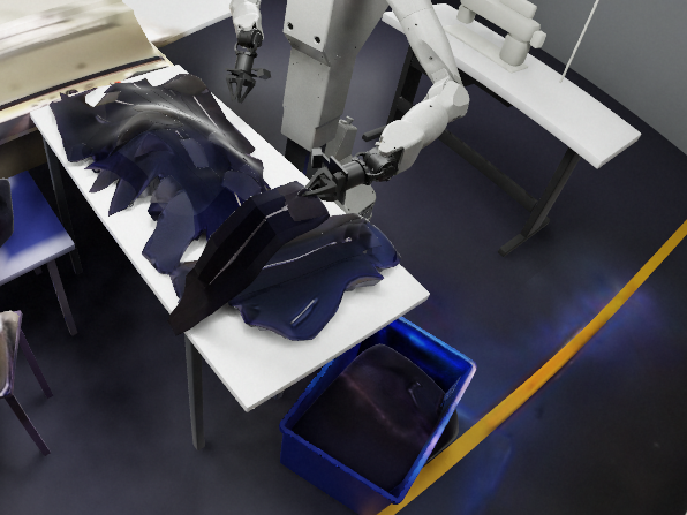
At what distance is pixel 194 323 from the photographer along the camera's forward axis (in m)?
1.305

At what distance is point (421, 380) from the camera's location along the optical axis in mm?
2094

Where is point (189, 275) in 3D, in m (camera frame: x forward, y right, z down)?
(1.338, -0.376, 0.043)

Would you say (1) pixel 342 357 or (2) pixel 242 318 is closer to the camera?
(2) pixel 242 318

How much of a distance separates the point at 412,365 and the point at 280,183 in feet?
2.940

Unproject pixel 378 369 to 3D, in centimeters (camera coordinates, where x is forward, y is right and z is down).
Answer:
(203.4, 13.1, 40.9)

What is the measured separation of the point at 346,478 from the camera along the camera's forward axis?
1.752 meters

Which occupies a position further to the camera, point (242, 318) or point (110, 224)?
point (110, 224)

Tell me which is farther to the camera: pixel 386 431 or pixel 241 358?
pixel 386 431

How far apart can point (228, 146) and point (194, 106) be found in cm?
33.4

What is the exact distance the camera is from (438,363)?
2143 mm

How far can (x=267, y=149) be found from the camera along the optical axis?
183.6 cm

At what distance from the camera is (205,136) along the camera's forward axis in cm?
167.9

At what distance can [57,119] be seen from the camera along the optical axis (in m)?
1.732

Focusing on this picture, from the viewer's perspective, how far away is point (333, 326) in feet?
4.637

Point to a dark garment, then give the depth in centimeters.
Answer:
(250,220), 120.6 centimeters

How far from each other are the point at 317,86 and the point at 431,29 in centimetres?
52.3

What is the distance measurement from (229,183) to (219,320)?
1.451 ft
